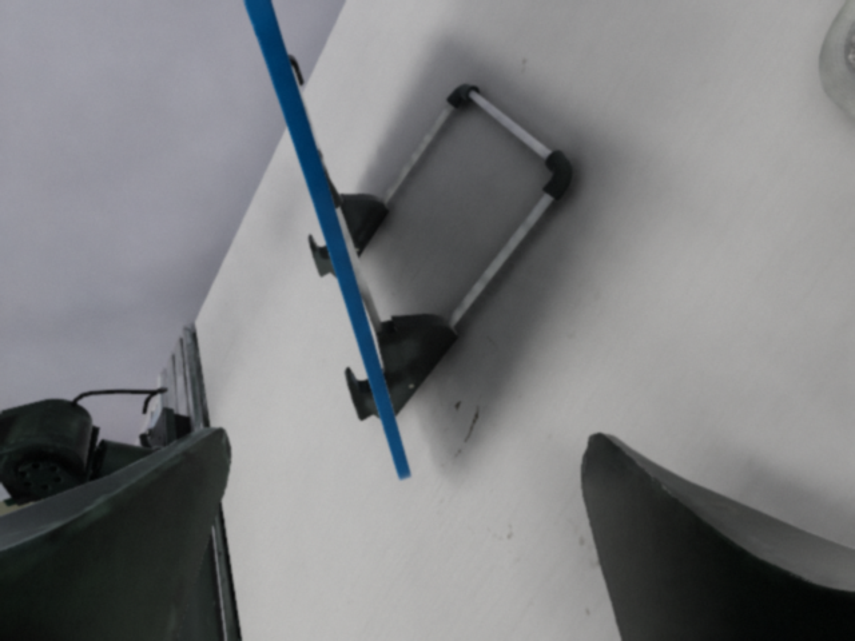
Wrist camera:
Q: Which way, and how far, should the hand shift sideways to be centered on the whiteboard stand at (402,338)?
A: Left: 0.3 inches.
Q: In this image, how far are the gripper's fingertips from the whiteboard at (279,79)?
[A] 6.0 inches
[B] 3.5 inches
A: B
Q: What advance is still needed to bring the fingertips level with point (444,299)?
[A] 6.3 inches
[B] 14.1 inches
[C] 9.4 inches
A: A
